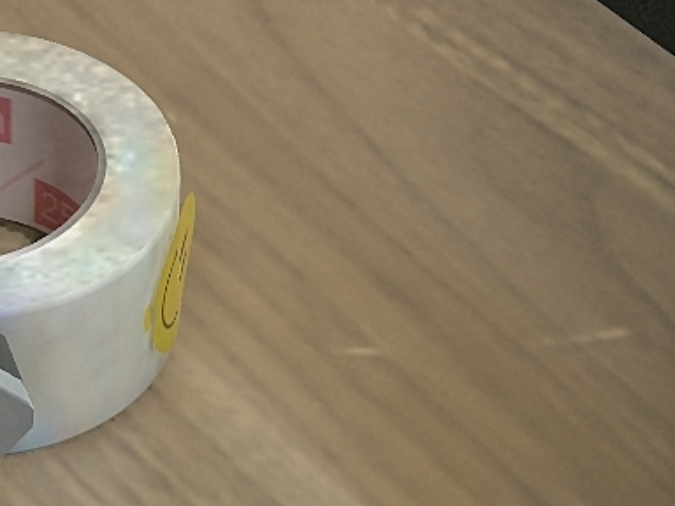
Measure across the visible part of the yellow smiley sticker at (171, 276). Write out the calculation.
Actual size ≈ 2.2 cm
Opposite edges: (160, 353), (181, 211)
Size in the image = √((181 - 160)² + (353 - 211)²) = 144 px
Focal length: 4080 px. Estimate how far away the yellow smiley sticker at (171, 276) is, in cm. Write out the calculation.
Distance = focal length × actual size / size in the image = 4080 × 2.2 / 144 = 62.3 cm
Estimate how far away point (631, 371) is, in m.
0.608
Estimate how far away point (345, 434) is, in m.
0.597
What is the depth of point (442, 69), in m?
0.666
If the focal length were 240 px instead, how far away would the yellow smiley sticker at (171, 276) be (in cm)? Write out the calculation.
Distance = focal length × actual size / size in the image = 240 × 2.2 / 144 = 3.7 cm
